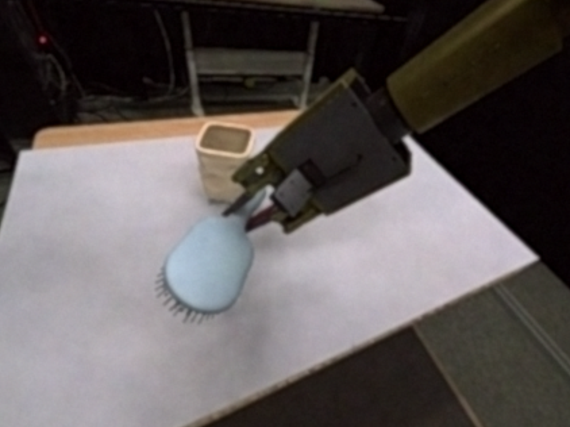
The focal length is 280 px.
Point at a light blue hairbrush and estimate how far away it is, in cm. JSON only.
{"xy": [201, 284], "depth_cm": 22.6}
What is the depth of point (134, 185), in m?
0.469
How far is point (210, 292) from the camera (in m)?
0.227
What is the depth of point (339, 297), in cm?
39.4
